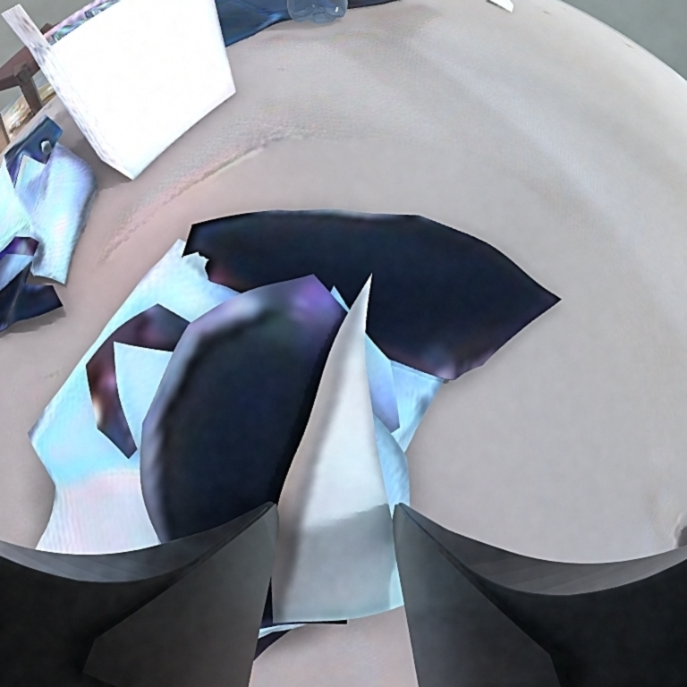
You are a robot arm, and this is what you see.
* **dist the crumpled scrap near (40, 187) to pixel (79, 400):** 18.4 centimeters
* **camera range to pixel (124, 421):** 13.7 centimeters
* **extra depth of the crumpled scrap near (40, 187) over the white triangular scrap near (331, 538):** 7.7 centimeters
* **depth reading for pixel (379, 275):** 16.9 centimeters
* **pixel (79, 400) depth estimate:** 14.6 centimeters
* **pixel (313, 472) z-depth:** 11.3 centimeters
